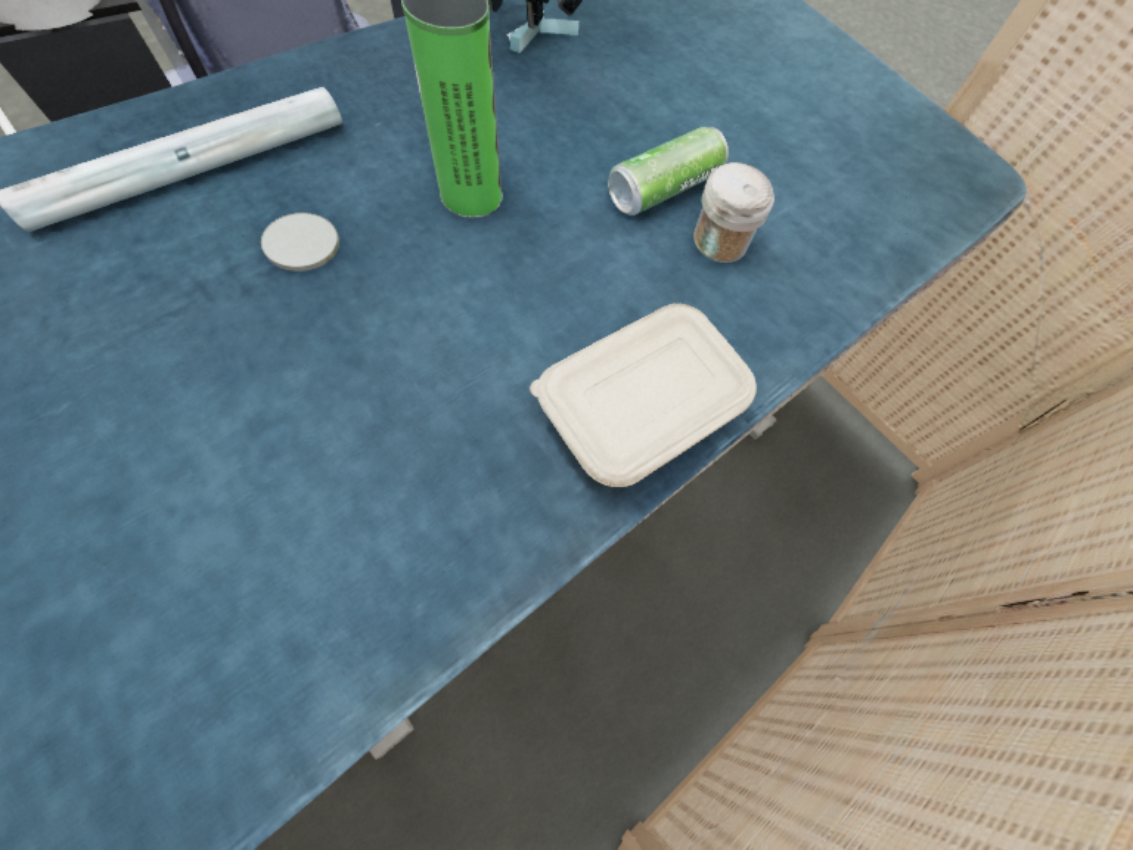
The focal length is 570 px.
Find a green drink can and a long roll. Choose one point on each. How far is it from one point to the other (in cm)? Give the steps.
Green drink can: at (633, 185), depth ≈ 61.9 cm
Long roll: at (204, 151), depth ≈ 57.0 cm
Gap in the image plane ≈ 43.0 cm
Depth gap = 61.9 − 57.0 = 4.9 cm
Total distance = √(gap in the image plane² + depth gap²) = √(43.0² + 4.9²) = 43.3 cm
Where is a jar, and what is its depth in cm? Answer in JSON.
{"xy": [717, 244], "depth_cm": 63.3}
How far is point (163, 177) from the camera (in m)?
0.56
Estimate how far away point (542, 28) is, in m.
0.77
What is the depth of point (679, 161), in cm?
64.1
